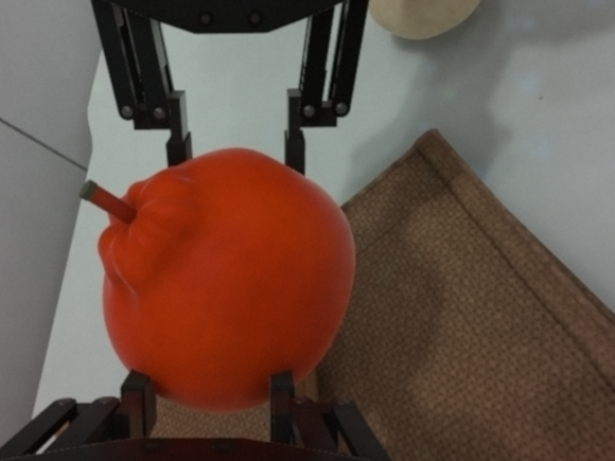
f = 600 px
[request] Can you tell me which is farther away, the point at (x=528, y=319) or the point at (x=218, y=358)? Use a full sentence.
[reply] Looking at the point at (x=528, y=319) and the point at (x=218, y=358), the one further back is the point at (x=528, y=319).
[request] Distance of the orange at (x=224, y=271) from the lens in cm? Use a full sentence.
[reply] The distance between the lens and the orange at (x=224, y=271) is 15.8 cm.
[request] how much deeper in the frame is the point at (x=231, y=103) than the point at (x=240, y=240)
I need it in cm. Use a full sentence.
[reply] How much farther the point at (x=231, y=103) is than the point at (x=240, y=240) from the camera: 28.5 cm.
